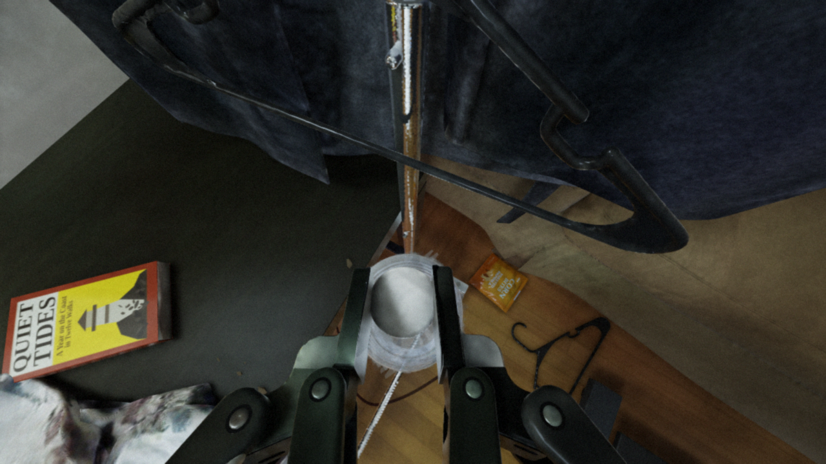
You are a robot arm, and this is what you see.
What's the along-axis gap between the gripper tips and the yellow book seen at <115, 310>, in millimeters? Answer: about 100mm
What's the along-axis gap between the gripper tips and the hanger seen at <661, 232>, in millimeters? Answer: about 47mm
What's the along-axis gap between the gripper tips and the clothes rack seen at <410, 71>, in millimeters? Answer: about 103mm
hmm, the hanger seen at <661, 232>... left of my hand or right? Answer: right
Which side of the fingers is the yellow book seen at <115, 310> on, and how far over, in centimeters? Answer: left 37.7cm
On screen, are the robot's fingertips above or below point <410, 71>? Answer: below
